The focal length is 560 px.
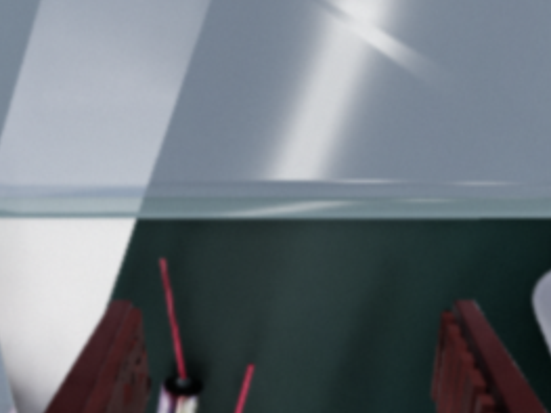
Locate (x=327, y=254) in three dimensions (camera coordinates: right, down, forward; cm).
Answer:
(1.4, 1.3, 15.4)

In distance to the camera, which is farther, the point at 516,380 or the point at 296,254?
the point at 296,254

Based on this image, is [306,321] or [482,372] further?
[306,321]

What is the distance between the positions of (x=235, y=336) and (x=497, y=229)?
7.8 centimetres

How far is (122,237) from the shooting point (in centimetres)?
15.3

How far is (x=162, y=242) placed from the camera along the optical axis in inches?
6.04

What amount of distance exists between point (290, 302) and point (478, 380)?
72 mm

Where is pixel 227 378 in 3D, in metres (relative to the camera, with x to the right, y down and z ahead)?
(-0.014, 0.049, 0.162)

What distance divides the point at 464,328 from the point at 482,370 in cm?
1.1

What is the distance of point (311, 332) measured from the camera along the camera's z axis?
0.520 ft

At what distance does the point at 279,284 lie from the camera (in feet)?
0.511

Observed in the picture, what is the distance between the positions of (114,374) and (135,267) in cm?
6.5

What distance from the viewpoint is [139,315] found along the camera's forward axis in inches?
4.22

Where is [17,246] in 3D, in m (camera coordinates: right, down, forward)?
(-0.070, 0.011, 0.154)

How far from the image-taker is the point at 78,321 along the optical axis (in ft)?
0.520

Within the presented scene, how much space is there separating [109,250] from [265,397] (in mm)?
60

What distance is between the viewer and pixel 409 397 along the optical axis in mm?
162

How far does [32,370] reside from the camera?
0.162 meters

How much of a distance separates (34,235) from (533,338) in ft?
0.462

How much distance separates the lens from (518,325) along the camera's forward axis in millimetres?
158
